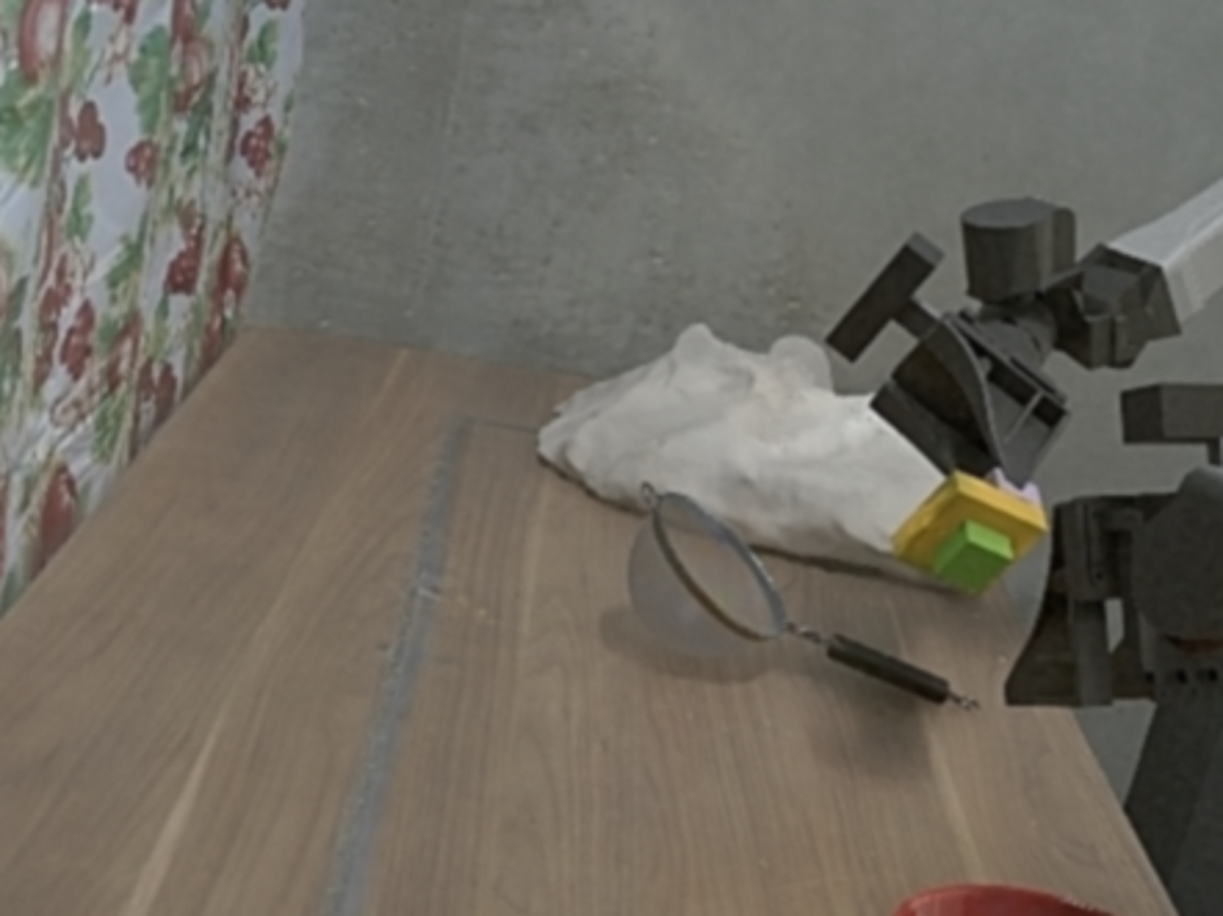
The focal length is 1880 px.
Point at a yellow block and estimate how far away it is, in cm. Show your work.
Position in the image: (994, 529)
Opposite edges: (915, 509), (1017, 556)
Span in the image = √((1017 - 915)² + (556 - 509)²) = 112 px
Actual span ≈ 6.7 cm
Depth = focal length × actual span / span in the image = 1880 × 6.7 / 112 = 112.5 cm
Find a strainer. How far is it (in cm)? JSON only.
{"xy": [679, 590], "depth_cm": 127.2}
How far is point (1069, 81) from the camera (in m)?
1.852
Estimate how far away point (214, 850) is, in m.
0.990
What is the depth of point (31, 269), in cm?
112.7
